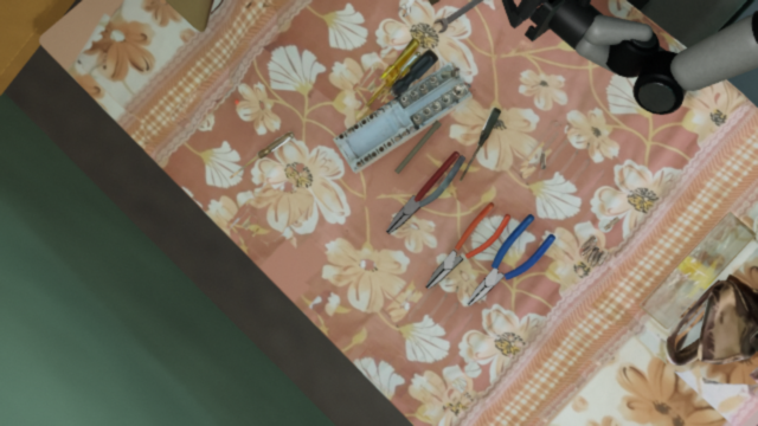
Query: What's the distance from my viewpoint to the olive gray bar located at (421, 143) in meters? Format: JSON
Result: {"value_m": 1.64}
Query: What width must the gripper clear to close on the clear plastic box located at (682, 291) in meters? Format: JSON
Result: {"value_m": 0.05}
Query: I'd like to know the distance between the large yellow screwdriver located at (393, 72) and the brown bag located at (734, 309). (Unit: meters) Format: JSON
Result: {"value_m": 0.59}
